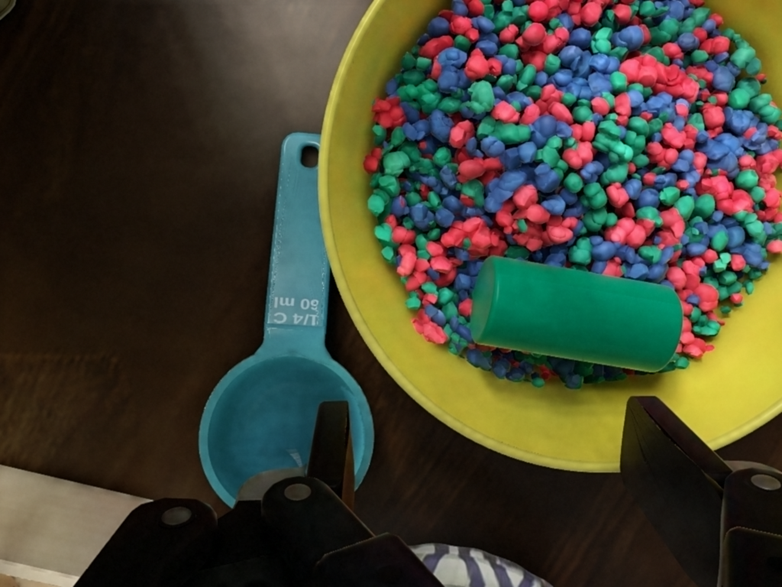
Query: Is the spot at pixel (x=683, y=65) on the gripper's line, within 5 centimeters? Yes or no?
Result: no
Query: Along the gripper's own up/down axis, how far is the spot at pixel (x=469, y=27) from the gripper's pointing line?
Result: up: 9.9 centimeters
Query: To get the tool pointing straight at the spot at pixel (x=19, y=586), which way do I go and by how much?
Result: left: 16.7 centimeters; down: 11.0 centimeters
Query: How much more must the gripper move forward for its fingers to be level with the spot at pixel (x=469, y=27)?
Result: approximately 7.3 centimeters
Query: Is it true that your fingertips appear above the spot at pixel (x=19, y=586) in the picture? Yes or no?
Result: yes
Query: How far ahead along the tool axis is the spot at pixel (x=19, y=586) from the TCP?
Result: approximately 9.2 centimeters
